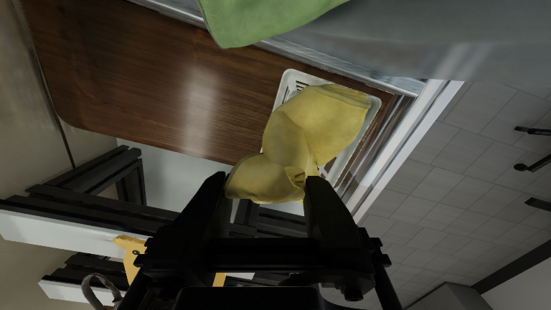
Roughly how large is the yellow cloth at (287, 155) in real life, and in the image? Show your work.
Actual span ≈ 7.5 cm
Edges: (252, 200), (344, 86)
Span in the image = √((344 - 252)² + (200 - 86)²) = 146 px
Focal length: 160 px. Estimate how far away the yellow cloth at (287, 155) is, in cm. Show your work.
Distance from the camera = focal length × actual span / span in the image = 160 × 7.5 / 146 = 8.2 cm
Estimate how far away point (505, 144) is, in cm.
118.2
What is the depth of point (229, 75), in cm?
20.5
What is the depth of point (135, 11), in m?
0.176
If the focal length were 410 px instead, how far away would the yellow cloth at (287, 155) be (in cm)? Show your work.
Distance from the camera = focal length × actual span / span in the image = 410 × 7.5 / 146 = 21.1 cm
